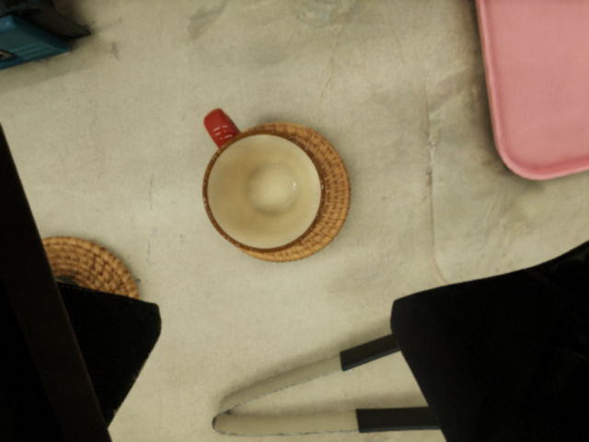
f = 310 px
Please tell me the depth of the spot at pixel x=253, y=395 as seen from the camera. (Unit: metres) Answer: 0.234m
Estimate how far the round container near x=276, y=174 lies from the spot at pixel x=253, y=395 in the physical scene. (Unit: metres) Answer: 0.167m
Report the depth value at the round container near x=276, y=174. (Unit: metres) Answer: 0.209m
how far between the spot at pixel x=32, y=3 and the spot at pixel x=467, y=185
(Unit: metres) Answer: 0.286m
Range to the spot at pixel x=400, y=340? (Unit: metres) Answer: 0.108m
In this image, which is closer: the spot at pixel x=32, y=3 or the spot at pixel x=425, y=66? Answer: the spot at pixel x=32, y=3
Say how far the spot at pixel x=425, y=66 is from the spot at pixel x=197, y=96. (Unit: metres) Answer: 0.158m
